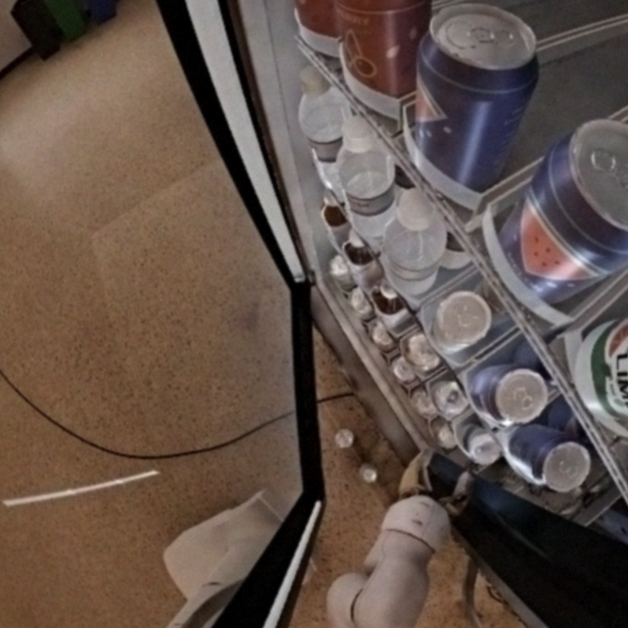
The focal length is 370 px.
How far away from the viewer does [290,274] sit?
3.052ft

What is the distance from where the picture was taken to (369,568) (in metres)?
0.408

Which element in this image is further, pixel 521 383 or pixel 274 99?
pixel 274 99

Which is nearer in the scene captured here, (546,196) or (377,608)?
(546,196)

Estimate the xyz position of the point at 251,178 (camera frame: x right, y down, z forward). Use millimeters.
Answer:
(-97, -196, 512)

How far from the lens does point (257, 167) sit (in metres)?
0.486

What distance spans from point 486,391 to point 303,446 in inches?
27.44

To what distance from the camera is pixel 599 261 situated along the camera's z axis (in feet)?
0.379

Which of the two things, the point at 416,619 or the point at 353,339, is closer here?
the point at 416,619

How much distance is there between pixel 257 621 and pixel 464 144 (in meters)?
0.457

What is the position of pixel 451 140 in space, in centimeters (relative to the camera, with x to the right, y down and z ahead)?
(7.3, -9.4, 17.3)

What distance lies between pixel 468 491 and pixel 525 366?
291 millimetres

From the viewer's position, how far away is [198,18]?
0.248 m

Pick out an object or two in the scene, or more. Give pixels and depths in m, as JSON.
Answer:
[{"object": "navy can", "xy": [591, 202], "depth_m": 0.099}, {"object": "dark blue cylinder", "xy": [517, 392], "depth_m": 0.309}]

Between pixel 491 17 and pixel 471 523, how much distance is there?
63.9 cm

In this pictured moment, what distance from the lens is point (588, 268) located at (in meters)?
0.125

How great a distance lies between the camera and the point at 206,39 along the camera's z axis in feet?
0.895

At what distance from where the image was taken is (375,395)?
1021mm
